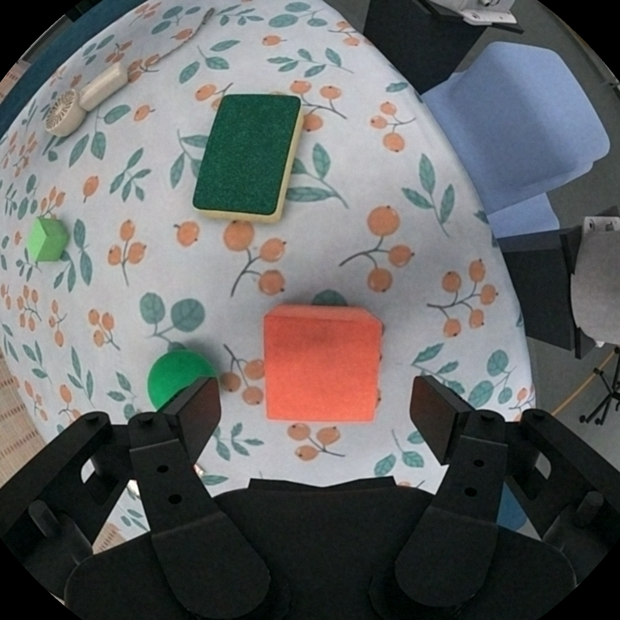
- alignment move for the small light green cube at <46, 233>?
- 28.2 centimetres left, 10.9 centimetres up.
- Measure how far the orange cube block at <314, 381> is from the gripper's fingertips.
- 4.4 centimetres.
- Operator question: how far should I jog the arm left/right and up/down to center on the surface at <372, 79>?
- 6.0 centimetres right, 25.5 centimetres up.
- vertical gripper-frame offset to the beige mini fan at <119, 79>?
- 30.0 centimetres up.
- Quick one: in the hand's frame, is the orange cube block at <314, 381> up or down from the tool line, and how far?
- 1.2 centimetres down.
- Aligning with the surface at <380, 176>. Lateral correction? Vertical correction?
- 5.8 centimetres right, 13.9 centimetres up.
